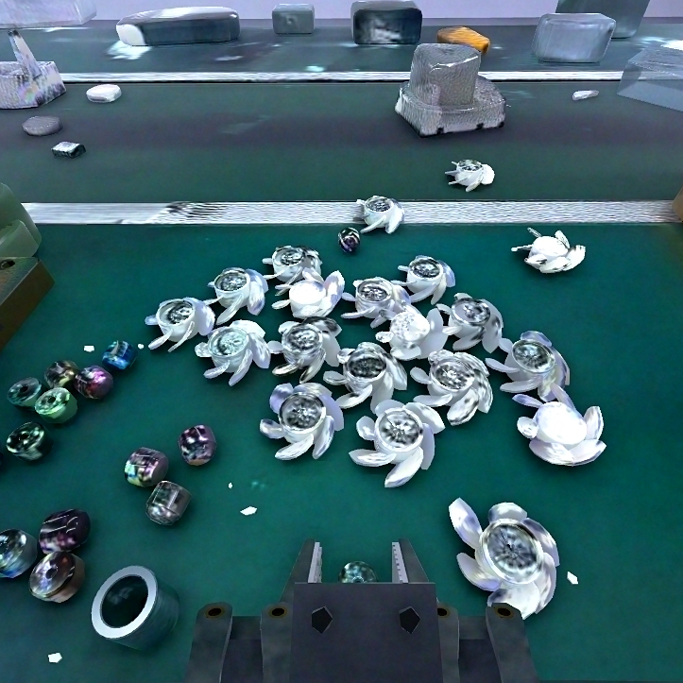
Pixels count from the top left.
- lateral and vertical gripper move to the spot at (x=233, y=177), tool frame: 14 cm to the left, 30 cm up
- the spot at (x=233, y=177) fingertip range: 43 cm
